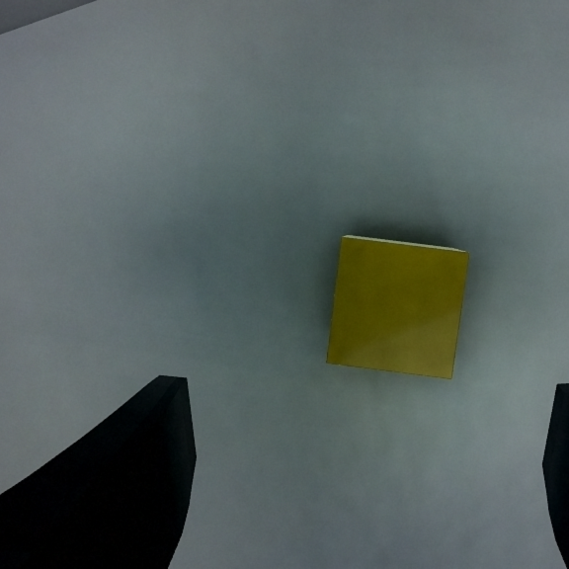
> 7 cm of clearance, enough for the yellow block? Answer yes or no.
yes
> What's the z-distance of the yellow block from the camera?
approx. 19.2 cm
